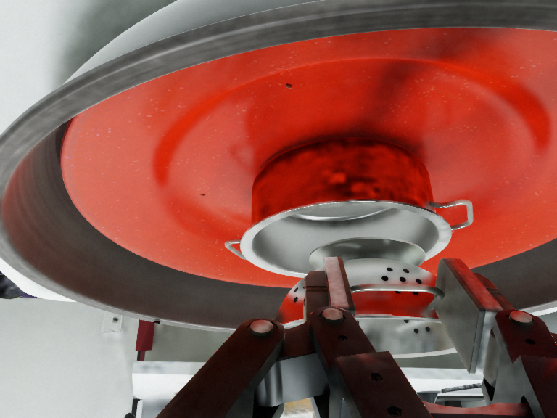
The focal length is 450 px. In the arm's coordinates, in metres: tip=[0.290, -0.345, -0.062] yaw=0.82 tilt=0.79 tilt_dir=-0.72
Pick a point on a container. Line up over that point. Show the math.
Container: at (357, 188)
Going straight down, the gripper lands at: (377, 205)
Error right in the picture ≈ -0.006 m
Error up in the picture ≈ 0.000 m
Picture right, in the arm's axes = (cos(yaw), sin(yaw)) = (cos(0.82), sin(0.82)) = (0.682, 0.731)
Picture up, in the arm's axes = (-sin(yaw), cos(yaw)) = (-0.731, 0.682)
Move = error right × picture right + error up × picture up = -0.006 × (0.682, 0.731) + 0.000 × (-0.731, 0.682) = (-0.004, -0.004) m
Goal = tip + move = (0.290, -0.345) + (-0.004, -0.004) = (0.286, -0.349) m
Length of the move = √((-0.004)² + (-0.004)²) = 0.006 m
Already lined up (within 0.02 m)? 0.006 < 0.02, so yes
